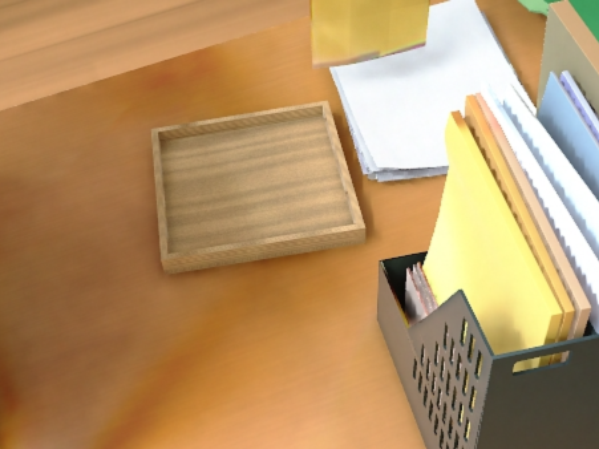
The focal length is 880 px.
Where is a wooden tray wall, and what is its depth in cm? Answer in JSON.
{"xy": [203, 253], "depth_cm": 98.3}
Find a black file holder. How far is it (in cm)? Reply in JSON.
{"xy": [562, 421], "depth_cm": 64.0}
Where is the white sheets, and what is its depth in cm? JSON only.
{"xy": [401, 176], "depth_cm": 105.0}
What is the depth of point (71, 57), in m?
2.638
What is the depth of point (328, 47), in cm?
108.5
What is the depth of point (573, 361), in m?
0.584
